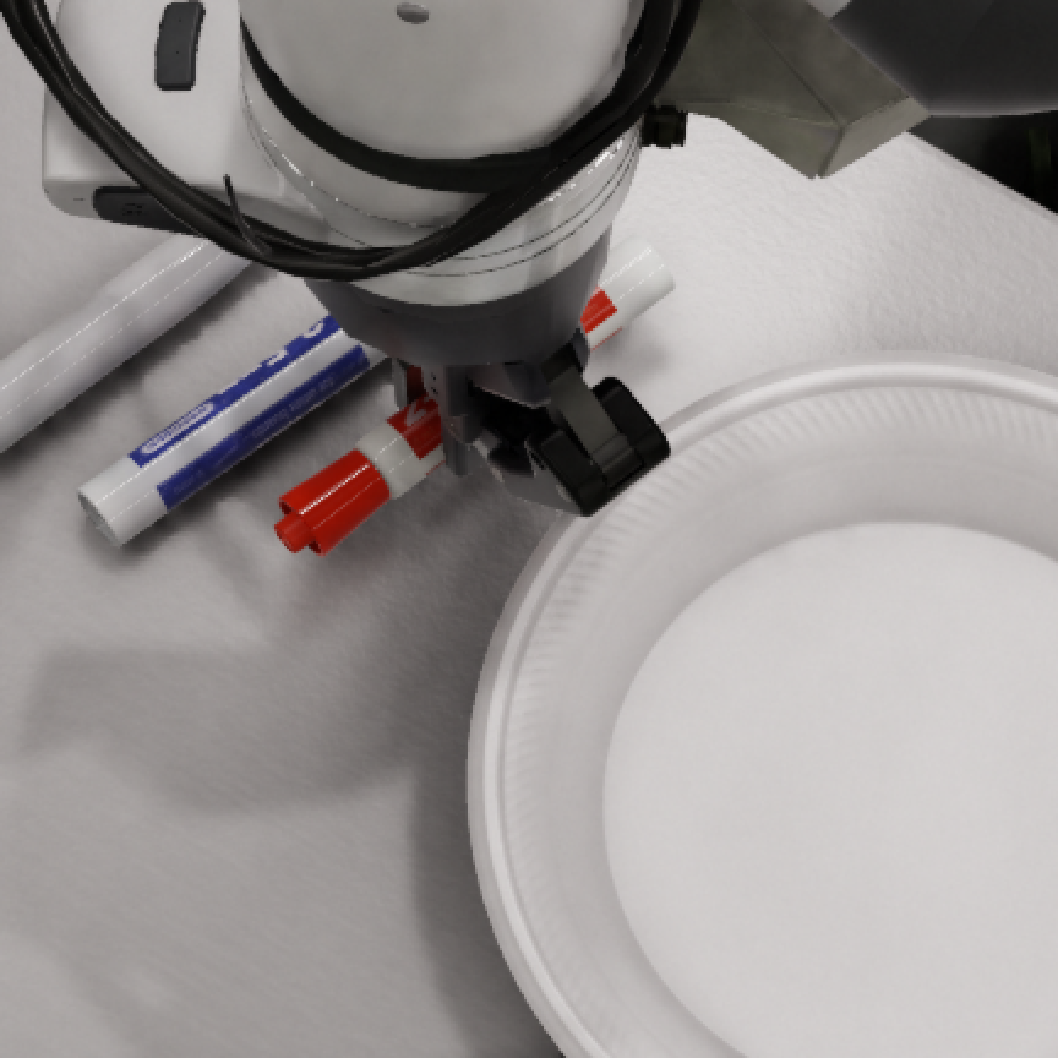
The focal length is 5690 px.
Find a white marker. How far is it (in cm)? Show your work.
Pixel: (182, 277)
Edges: (84, 301), (127, 359)
Span in pixels = √((127 - 84)² + (359 - 301)²) = 72 px
True span ≈ 1.8 cm
Distance from the camera = focal length · true span / span in pixels = 5690 · 1.8 / 72 = 142.2 cm
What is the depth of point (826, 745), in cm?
143.6
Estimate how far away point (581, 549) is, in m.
1.42
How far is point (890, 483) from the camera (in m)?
1.45
